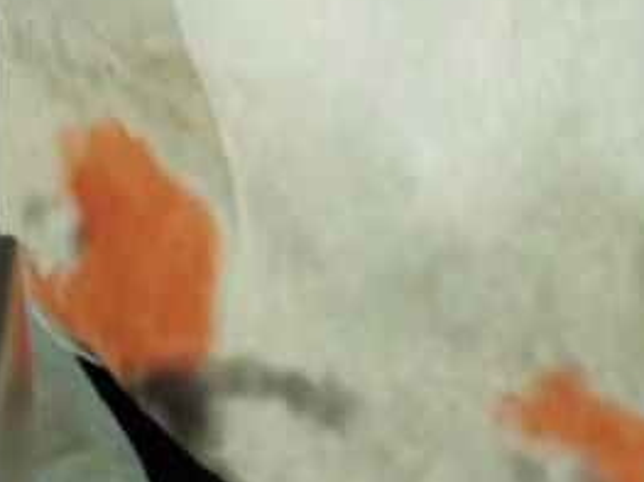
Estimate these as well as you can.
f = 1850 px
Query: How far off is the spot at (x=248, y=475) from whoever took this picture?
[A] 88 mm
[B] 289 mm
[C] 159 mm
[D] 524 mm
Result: C
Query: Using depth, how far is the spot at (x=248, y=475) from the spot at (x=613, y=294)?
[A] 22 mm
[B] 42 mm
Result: B
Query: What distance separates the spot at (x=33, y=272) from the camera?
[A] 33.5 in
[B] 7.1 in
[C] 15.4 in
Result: B
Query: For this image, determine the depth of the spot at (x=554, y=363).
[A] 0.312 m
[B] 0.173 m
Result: B
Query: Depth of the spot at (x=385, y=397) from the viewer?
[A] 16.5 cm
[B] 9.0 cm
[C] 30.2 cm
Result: A
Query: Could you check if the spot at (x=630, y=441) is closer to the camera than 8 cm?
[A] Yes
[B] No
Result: B
